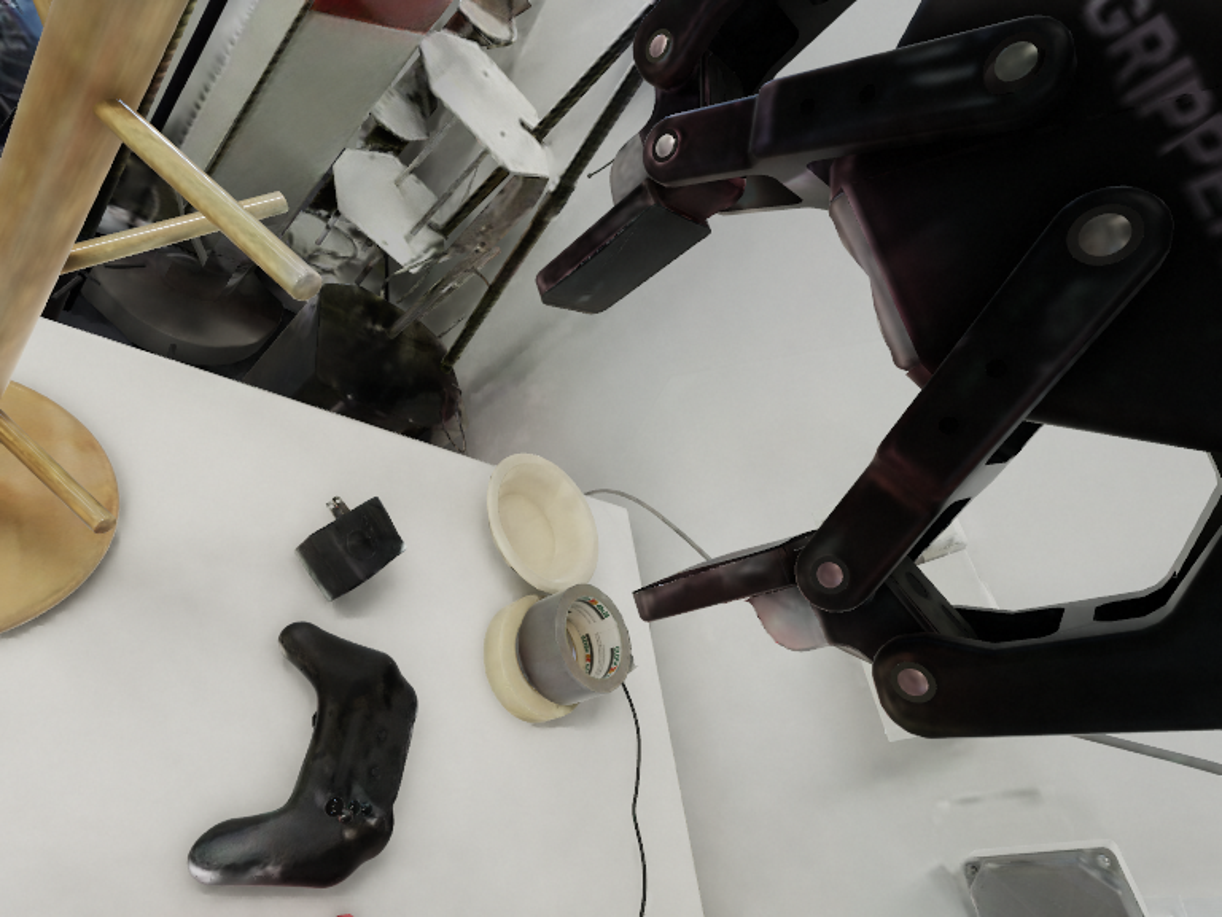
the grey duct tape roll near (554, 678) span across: 0.111m
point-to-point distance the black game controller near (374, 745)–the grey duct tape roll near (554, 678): 0.172m
